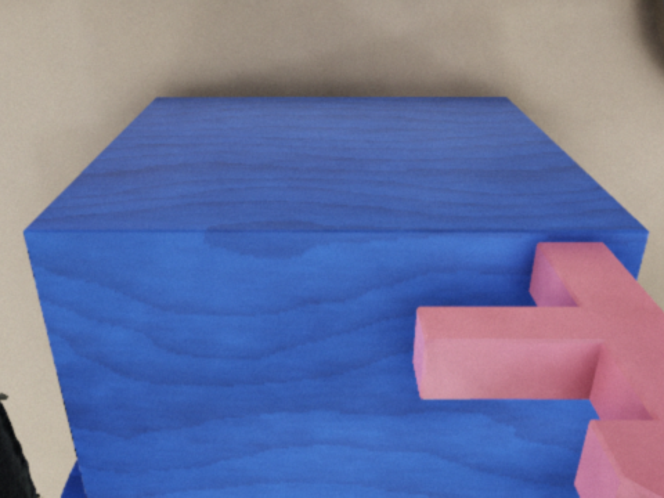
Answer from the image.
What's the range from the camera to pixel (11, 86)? 5 inches
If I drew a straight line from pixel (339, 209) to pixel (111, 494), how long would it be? 2 inches
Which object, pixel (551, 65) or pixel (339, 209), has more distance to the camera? pixel (551, 65)
